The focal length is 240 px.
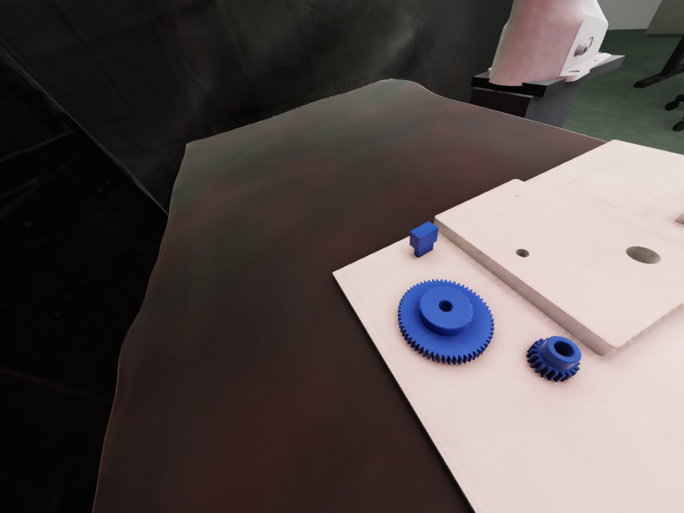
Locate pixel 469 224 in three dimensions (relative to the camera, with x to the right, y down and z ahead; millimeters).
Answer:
(117, -30, 220)

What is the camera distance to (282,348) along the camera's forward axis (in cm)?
19.0

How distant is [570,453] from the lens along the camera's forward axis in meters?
0.118

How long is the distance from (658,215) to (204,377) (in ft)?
1.308

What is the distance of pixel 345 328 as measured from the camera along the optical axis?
193 mm

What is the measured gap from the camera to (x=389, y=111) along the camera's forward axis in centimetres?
53.0

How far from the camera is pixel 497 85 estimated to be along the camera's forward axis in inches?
19.86

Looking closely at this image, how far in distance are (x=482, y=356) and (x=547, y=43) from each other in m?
0.577

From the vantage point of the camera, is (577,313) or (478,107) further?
(478,107)

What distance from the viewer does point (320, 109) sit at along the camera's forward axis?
628 mm

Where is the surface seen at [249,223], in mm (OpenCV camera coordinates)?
(-123, -44, 322)

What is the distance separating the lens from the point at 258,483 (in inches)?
5.36

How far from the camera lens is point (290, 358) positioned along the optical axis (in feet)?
0.602

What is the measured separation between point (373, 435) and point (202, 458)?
0.349 feet

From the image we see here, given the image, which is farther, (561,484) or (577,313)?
(577,313)

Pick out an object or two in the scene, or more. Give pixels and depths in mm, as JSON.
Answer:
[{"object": "blue block", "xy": [423, 238], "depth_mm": 204}, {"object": "small blue gear", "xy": [557, 359], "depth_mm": 130}, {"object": "large blue gear", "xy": [458, 317], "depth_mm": 154}]

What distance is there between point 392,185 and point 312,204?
0.361 ft

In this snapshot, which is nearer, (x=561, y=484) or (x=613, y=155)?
(x=561, y=484)
